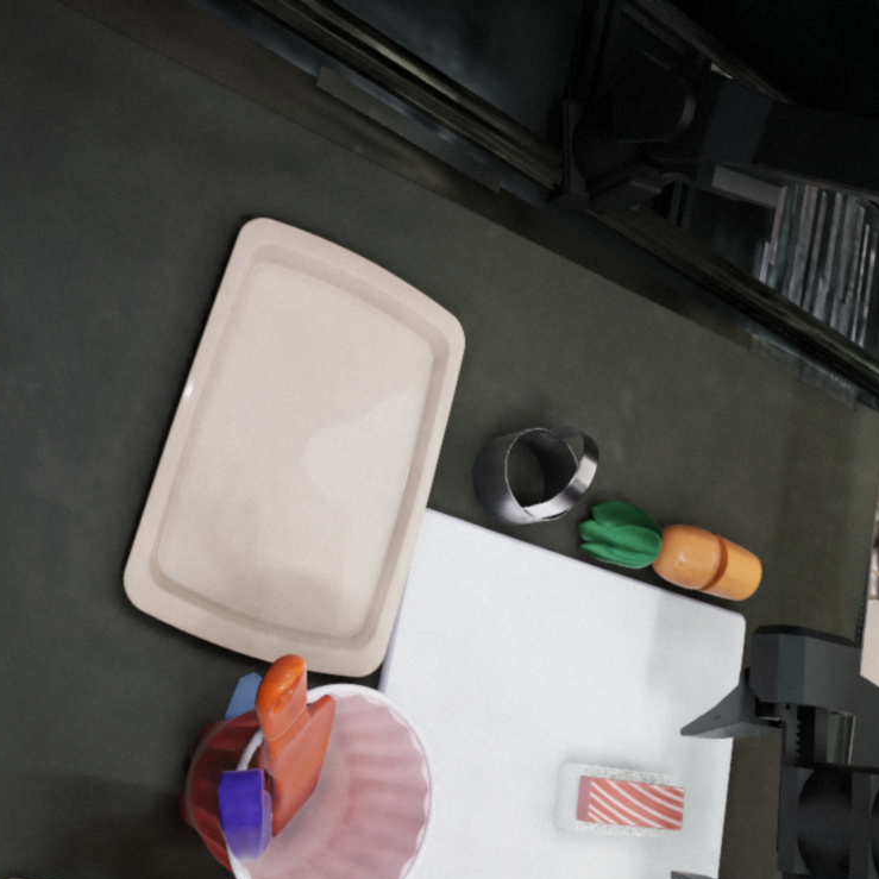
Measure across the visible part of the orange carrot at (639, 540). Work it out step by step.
True size ≈ 9.5 cm
Edge pixels: (583, 522), (718, 565)
Apparent size = √((718 - 583)² + (565 - 522)²) = 142 px
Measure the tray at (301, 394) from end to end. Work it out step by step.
True size ≈ 22.6 cm
Edge pixels: (241, 652), (369, 260)
Apparent size = √((369 - 241)² + (652 - 260)²) = 412 px
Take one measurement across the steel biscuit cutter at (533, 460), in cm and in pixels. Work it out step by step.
True size ≈ 5.6 cm
Edge pixels: (529, 429), (543, 520)
Apparent size = √((543 - 529)² + (520 - 429)²) = 92 px
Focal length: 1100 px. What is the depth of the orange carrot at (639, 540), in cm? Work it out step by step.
Depth = focal length · true size / apparent size = 1100 · 9.5 / 142 = 73.6 cm
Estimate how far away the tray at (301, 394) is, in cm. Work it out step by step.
Depth = focal length · true size / apparent size = 1100 · 22.6 / 412 = 60.3 cm
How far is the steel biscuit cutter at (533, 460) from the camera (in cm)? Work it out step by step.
Depth = focal length · true size / apparent size = 1100 · 5.6 / 92 = 67.0 cm
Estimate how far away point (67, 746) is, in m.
0.504
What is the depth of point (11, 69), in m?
0.533
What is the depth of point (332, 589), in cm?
59.0
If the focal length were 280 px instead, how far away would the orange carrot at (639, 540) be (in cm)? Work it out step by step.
Depth = focal length · true size / apparent size = 280 · 9.5 / 142 = 18.7 cm
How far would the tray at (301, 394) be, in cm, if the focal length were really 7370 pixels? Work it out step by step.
Depth = focal length · true size / apparent size = 7370 · 22.6 / 412 = 404.3 cm
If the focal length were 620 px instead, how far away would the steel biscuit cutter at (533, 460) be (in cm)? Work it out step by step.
Depth = focal length · true size / apparent size = 620 · 5.6 / 92 = 37.7 cm
